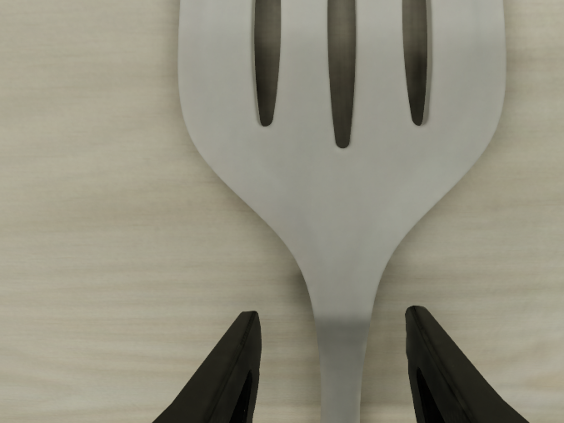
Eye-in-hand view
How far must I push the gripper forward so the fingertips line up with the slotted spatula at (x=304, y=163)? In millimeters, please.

6

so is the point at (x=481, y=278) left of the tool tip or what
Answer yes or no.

no

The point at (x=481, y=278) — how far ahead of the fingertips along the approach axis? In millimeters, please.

23

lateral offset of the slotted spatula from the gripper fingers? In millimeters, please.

left: 8

